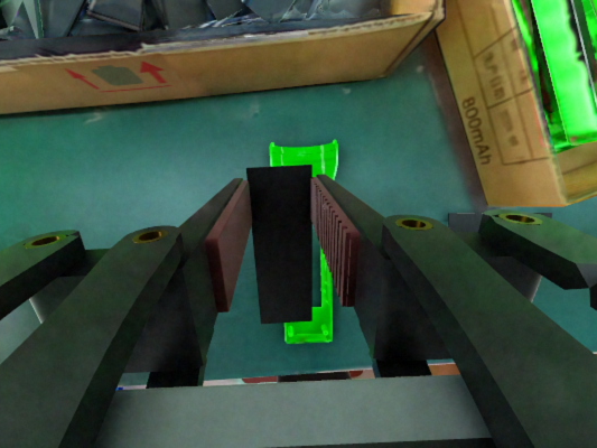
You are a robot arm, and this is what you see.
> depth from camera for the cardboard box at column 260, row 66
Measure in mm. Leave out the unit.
175
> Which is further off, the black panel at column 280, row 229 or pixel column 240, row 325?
pixel column 240, row 325
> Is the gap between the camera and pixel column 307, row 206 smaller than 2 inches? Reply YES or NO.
NO
